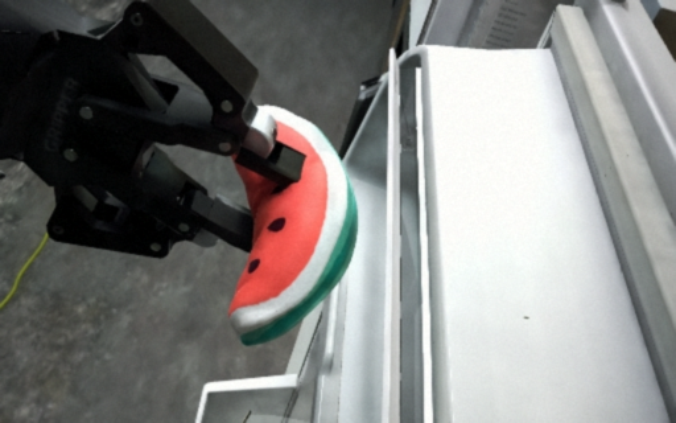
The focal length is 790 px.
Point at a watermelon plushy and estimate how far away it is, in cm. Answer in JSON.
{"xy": [264, 304], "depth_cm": 31.1}
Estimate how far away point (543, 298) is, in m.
0.34
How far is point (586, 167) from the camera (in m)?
0.41
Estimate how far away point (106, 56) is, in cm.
31.9
